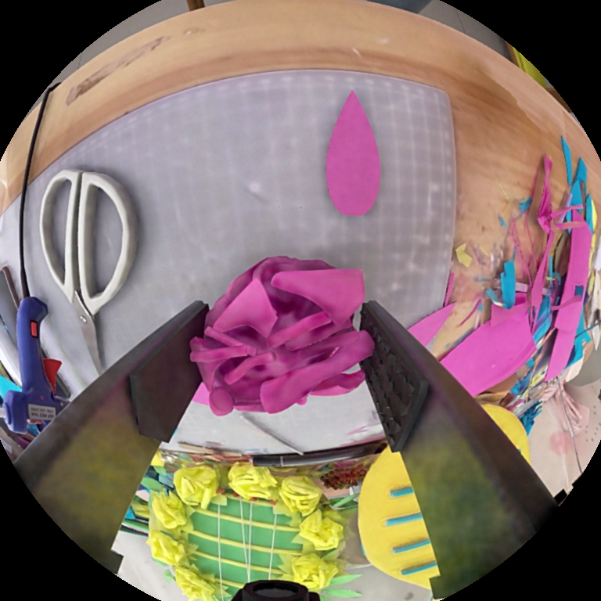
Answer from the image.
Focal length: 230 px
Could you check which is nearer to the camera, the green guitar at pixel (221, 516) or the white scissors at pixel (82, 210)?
white scissors
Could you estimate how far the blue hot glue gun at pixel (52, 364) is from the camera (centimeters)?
10.6
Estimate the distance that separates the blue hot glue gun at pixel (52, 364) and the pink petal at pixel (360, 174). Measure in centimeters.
26.5
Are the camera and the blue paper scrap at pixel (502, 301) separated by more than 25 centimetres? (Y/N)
N.
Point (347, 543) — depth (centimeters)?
14.6
